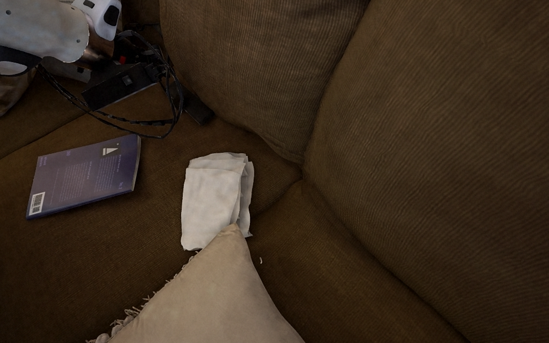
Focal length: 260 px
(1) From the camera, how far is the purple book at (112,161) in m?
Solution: approx. 0.586 m
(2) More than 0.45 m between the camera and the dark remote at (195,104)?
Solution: yep
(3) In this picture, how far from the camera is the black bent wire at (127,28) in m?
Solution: approx. 0.818 m
